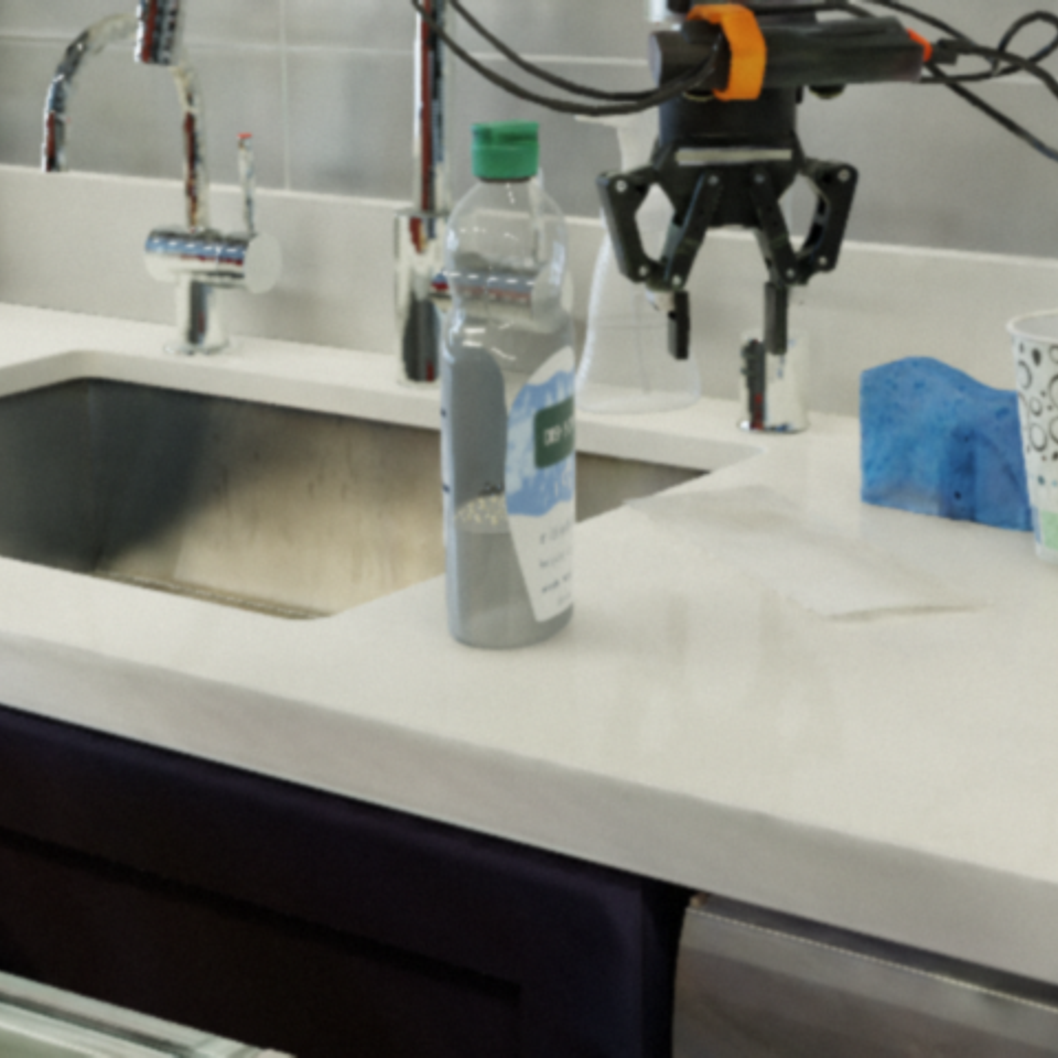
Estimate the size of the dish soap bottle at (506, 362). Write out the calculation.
Actual size ≈ 20.5 cm
Edge pixels: (506, 179), (506, 650)
Size in pixels = 650 - 179 = 471 px
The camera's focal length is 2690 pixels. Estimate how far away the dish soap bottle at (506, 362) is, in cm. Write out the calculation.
Depth = focal length * actual size / size in pixels = 2690 * 20.5 / 471 = 117.1 cm
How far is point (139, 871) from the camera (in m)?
1.242
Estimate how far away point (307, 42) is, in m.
1.837
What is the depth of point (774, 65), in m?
1.331
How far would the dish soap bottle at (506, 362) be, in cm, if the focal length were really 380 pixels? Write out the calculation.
Depth = focal length * actual size / size in pixels = 380 * 20.5 / 471 = 16.5 cm
